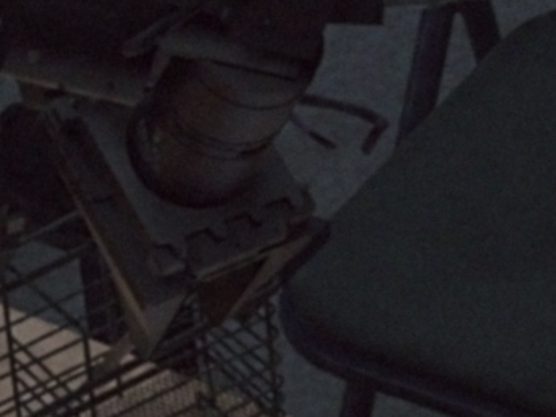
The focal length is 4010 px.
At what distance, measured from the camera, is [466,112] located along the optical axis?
2480 mm

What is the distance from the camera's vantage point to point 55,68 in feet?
5.303

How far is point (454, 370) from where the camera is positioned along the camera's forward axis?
231.2 cm

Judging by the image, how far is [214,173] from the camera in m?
1.678

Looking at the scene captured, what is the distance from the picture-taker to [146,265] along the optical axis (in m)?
1.713

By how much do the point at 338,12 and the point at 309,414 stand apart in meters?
1.361

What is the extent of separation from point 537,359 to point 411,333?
3.10 inches

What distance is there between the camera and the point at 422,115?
252.6 centimetres

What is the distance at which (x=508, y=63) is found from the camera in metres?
2.518

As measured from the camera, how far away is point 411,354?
7.626ft

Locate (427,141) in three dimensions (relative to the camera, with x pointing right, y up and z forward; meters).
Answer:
(0.092, 0.041, 2.462)

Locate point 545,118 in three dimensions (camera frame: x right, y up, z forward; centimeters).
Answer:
(16.4, 5.5, 246.6)

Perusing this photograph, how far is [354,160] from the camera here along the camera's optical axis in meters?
3.174

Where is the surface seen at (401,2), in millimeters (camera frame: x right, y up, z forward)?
(49, 82, 1599)
